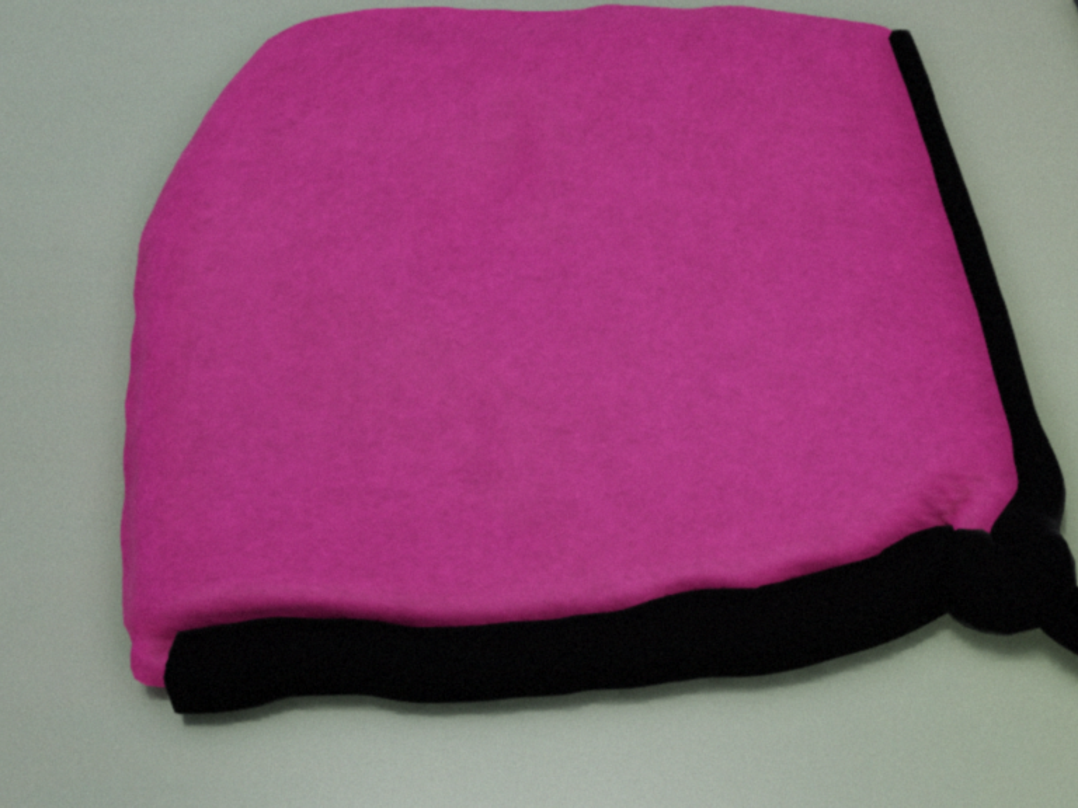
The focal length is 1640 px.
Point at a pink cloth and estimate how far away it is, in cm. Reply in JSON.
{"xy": [754, 378], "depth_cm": 30.3}
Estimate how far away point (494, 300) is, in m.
0.32
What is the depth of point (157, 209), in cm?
34.1
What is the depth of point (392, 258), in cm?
32.4
